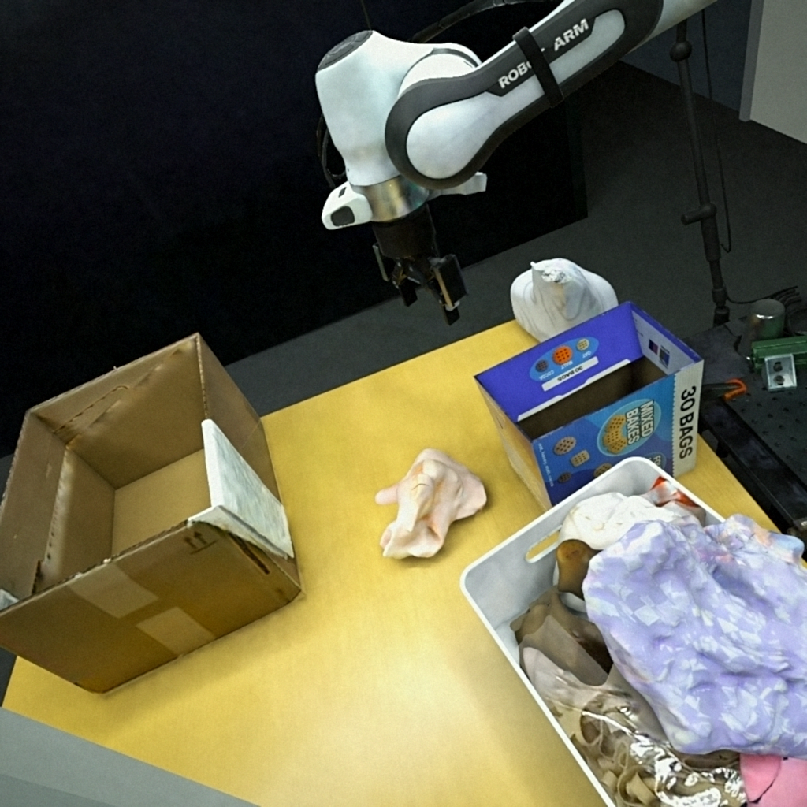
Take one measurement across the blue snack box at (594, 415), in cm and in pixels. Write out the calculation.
Real span: about 29.9 cm
Edge pixels: (508, 456), (702, 364)
Span in pixels = sqrt((702 - 508)^2 + (456 - 364)^2) = 215 px
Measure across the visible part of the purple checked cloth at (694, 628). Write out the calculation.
Real span: about 23.0 cm
Edge pixels: (694, 516), (694, 754)
Span in pixels = 754 - 516 = 238 px
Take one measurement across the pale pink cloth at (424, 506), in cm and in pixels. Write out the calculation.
Real span: about 20.2 cm
Edge pixels: (382, 546), (466, 467)
Span in pixels = sqrt((466 - 382)^2 + (546 - 467)^2) = 115 px
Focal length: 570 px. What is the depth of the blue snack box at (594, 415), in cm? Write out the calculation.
Depth = focal length * real span / span in pixels = 570 * 29.9 / 215 = 79.3 cm
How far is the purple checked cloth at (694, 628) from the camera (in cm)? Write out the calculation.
Depth = focal length * real span / span in pixels = 570 * 23.0 / 238 = 55.1 cm
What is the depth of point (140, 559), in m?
0.76
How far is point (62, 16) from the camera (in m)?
1.81
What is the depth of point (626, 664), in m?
0.57
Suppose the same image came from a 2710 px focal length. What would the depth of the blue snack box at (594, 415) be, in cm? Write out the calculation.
Depth = focal length * real span / span in pixels = 2710 * 29.9 / 215 = 376.9 cm
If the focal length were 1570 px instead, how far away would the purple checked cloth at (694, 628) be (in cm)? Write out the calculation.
Depth = focal length * real span / span in pixels = 1570 * 23.0 / 238 = 151.7 cm
